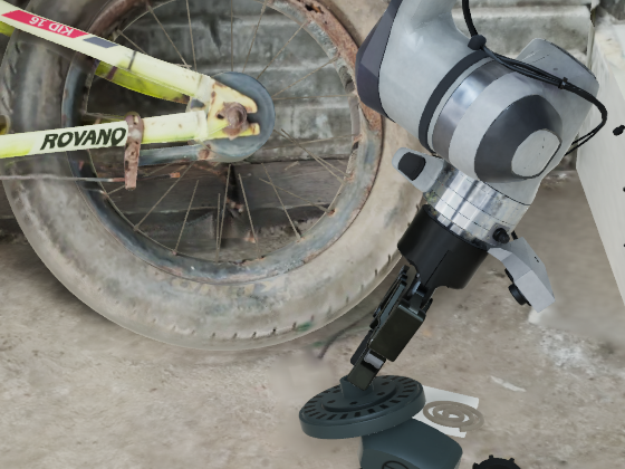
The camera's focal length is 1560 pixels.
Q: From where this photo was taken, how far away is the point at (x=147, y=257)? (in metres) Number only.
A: 1.56
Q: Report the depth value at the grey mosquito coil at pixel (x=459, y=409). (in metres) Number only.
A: 1.50
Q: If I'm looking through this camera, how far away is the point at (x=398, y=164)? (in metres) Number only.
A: 1.46
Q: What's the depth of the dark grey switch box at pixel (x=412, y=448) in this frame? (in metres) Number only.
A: 1.42
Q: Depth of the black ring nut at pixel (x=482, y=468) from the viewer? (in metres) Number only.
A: 1.46
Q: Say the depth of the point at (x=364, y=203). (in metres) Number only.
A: 1.62
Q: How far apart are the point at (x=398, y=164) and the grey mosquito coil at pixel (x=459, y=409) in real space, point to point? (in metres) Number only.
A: 0.24
